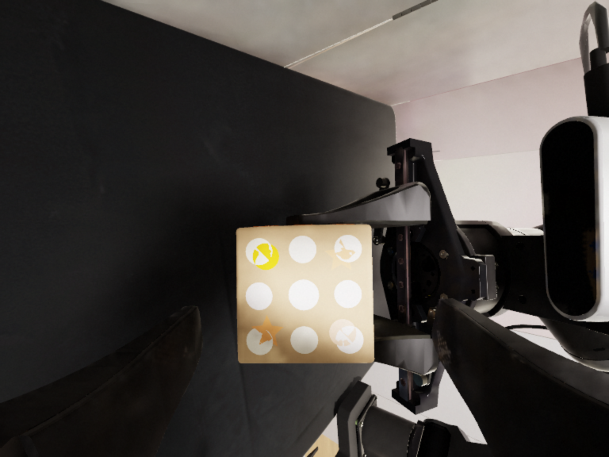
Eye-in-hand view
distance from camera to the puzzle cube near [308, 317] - 0.110 metres
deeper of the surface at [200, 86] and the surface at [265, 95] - the surface at [265, 95]
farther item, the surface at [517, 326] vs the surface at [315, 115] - the surface at [315, 115]
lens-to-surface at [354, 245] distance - 0.109 metres
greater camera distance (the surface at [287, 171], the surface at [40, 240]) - the surface at [287, 171]
